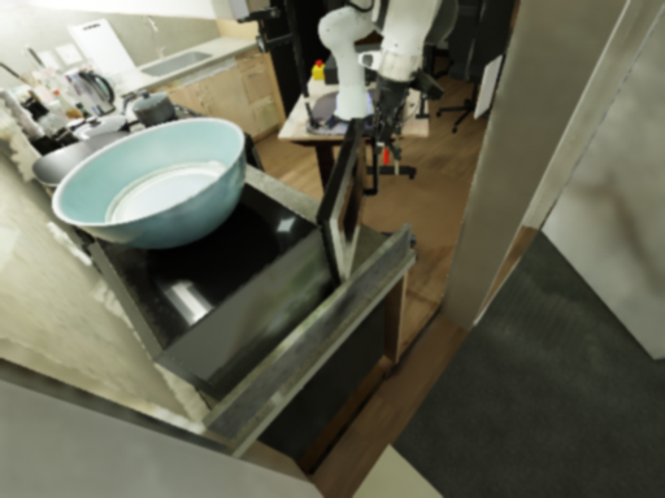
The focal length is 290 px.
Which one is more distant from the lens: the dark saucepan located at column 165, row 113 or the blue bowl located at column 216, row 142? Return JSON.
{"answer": "dark saucepan"}
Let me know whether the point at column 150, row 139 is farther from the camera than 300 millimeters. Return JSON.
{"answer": true}
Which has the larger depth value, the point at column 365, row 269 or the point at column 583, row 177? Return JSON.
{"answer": "point at column 583, row 177"}
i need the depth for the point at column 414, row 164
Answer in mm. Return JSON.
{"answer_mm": 2541}
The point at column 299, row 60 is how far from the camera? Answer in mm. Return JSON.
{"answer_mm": 1480}
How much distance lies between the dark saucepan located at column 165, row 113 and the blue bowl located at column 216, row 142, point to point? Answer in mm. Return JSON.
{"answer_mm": 1163}
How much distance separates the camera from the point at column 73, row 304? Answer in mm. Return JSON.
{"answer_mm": 395}
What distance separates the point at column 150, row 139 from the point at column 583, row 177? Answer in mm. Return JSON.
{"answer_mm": 1892}
